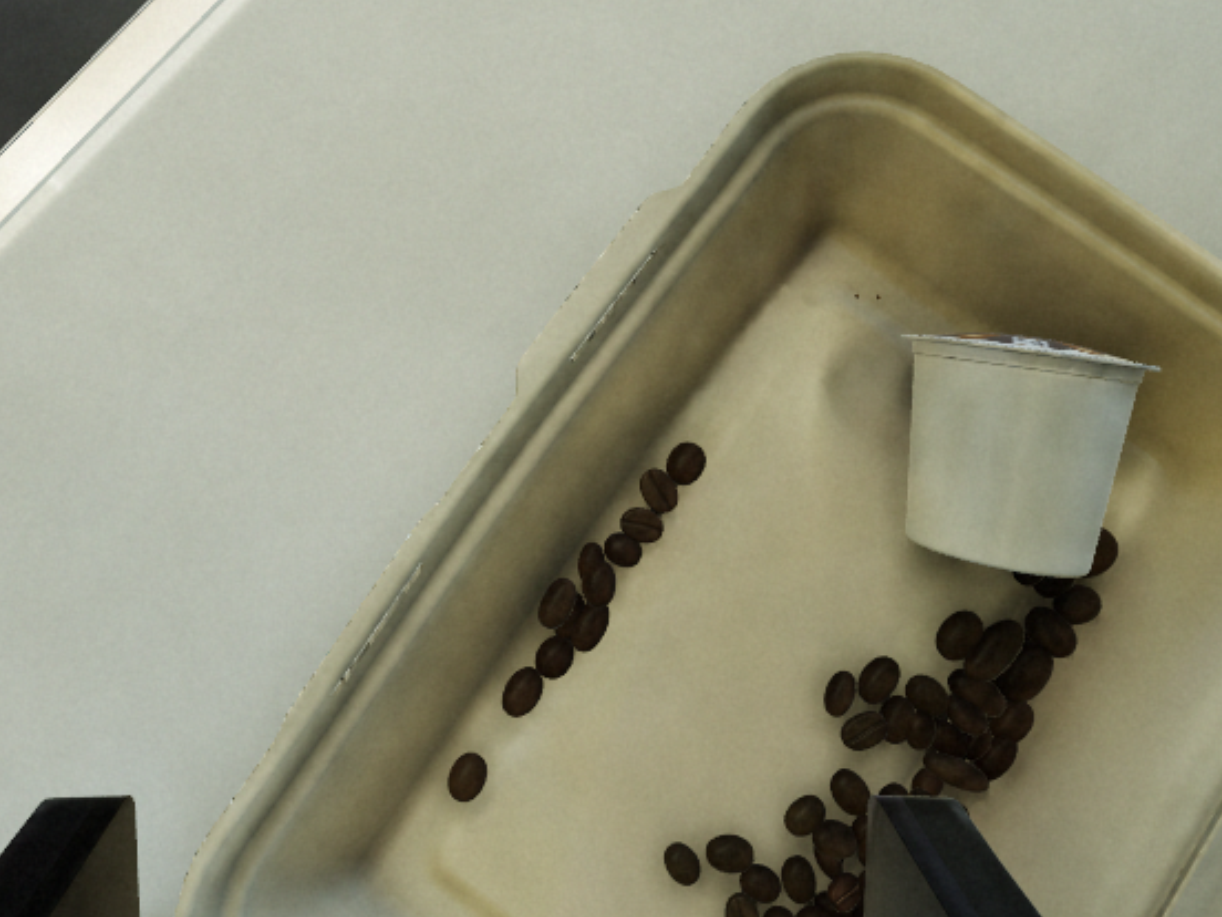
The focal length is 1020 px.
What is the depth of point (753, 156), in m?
0.22
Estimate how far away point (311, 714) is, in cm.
19.4
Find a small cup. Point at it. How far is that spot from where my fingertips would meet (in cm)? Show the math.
Where the fingertips would meet: pixel (501, 858), depth ≈ 9.5 cm
Small cup: pixel (997, 406), depth ≈ 20.4 cm
Forward = object depth - fingertip depth = 20.4 - 9.5 = 10.9 cm
Right of the fingertips ≈ 9.8 cm
Down from the fingertips ≈ -3.3 cm
Distance = √(forward² + right² + down²) = √(10.9² + 9.8² + (-3.3)²) = 15.0 cm
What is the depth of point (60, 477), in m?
0.24
